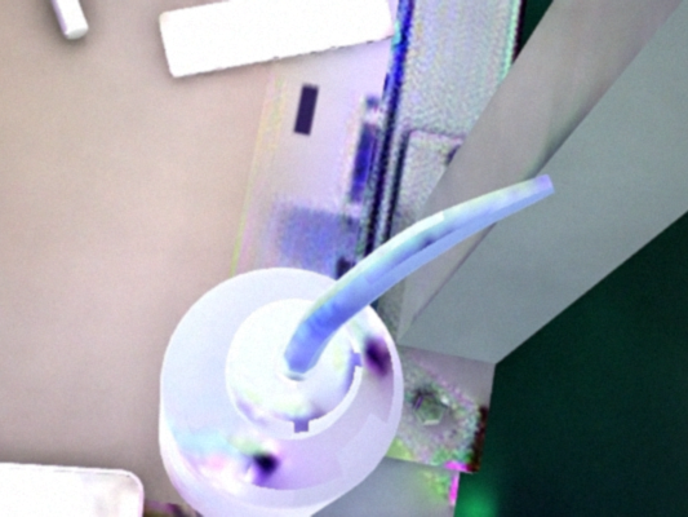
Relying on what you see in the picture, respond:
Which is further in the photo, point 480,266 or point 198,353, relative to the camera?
point 480,266

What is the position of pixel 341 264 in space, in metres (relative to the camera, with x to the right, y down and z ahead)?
(-0.001, 0.002, 0.441)

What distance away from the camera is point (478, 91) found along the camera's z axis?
0.46 meters

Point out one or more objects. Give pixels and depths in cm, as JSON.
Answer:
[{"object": "white stylus", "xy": [75, 29], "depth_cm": 44.3}]

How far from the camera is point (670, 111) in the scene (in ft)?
0.79

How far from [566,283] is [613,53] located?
11.5 centimetres

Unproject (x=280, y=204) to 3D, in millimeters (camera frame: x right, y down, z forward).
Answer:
(-21, -17, 444)

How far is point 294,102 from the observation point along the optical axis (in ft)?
1.49

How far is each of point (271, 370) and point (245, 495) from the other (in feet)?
0.12

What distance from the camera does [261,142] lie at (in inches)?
17.68

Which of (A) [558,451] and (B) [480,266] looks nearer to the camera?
(B) [480,266]

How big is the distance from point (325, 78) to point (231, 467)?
177mm

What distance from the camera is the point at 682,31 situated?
0.21 m

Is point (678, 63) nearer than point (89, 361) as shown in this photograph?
Yes

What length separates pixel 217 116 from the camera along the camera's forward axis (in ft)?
1.48

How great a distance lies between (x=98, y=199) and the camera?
438mm

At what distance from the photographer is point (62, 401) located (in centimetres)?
42.0

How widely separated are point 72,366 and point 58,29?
0.369ft
